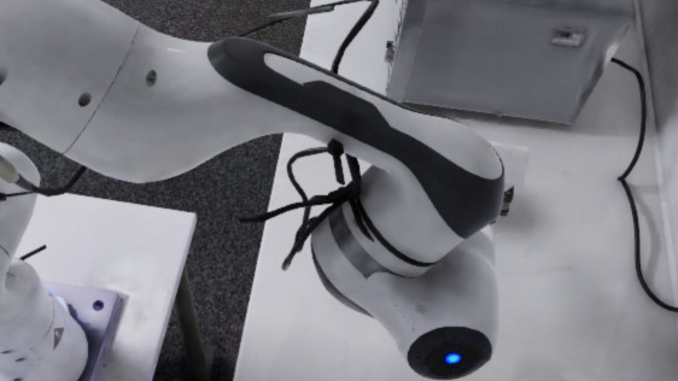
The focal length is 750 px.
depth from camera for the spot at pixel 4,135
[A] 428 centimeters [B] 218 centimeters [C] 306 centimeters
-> [B]
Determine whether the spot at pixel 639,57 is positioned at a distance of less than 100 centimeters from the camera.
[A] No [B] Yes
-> [A]
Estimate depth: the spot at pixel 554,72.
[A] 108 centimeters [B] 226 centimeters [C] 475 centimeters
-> [A]
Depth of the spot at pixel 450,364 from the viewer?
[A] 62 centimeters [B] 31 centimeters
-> [A]
